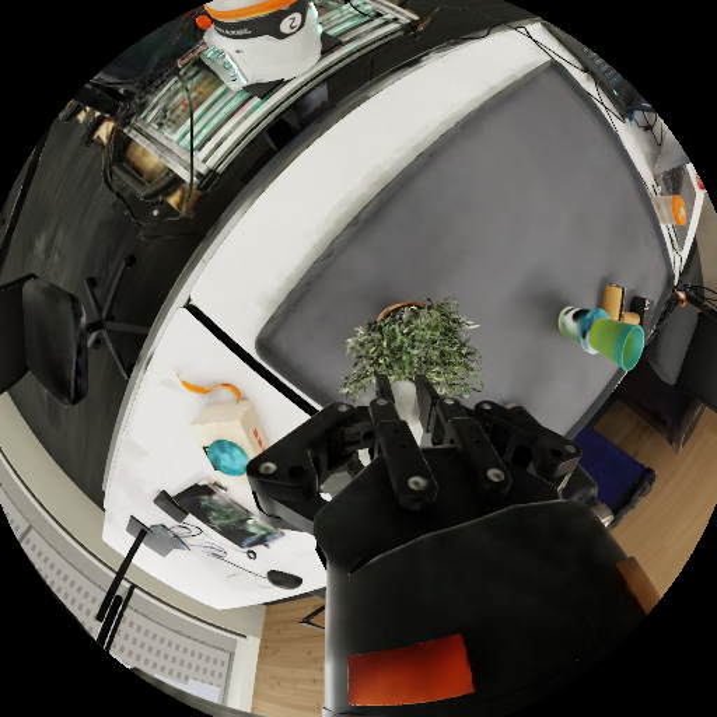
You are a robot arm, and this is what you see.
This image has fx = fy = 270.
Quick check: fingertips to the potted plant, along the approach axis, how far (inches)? 3.1 inches from the fingertips.
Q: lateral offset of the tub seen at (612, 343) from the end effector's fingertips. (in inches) 12.5 inches right, approximately.
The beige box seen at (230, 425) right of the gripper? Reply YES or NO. NO.
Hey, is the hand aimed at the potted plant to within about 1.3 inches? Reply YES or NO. YES.
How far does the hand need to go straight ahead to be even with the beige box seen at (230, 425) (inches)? It's 5.9 inches.
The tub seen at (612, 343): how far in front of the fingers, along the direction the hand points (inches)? I'd say 2.9 inches.
